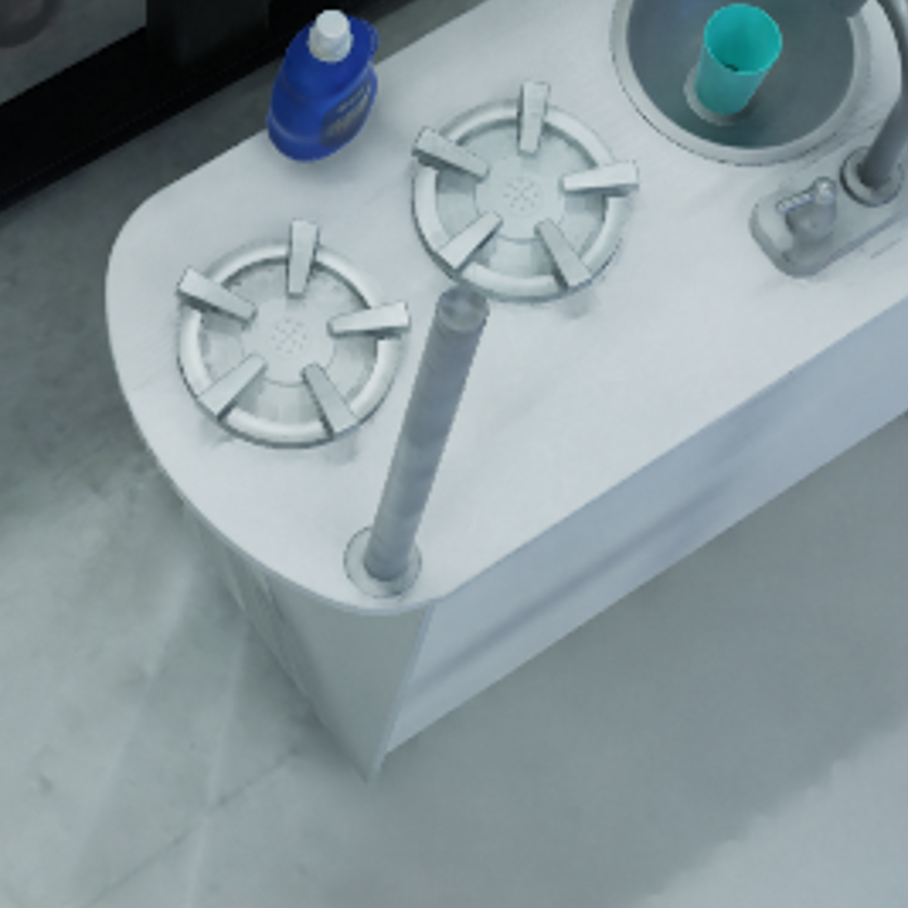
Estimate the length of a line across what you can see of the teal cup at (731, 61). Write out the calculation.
Actual size ≈ 7.3 cm
Endpoints: (708, 108), (758, 8)
Apparent size = sqrt((758 - 708)^2 + (108 - 8)^2) = 112 px
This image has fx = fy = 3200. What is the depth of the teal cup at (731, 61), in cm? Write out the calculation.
Distance = focal length * actual size / apparent size = 3200 * 7.3 / 112 = 208.6 cm
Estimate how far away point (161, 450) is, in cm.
185.6
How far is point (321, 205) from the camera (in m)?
1.923
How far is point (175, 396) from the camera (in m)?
1.869
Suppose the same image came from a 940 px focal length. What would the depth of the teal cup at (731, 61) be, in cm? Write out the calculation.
Distance = focal length * actual size / apparent size = 940 * 7.3 / 112 = 61.3 cm
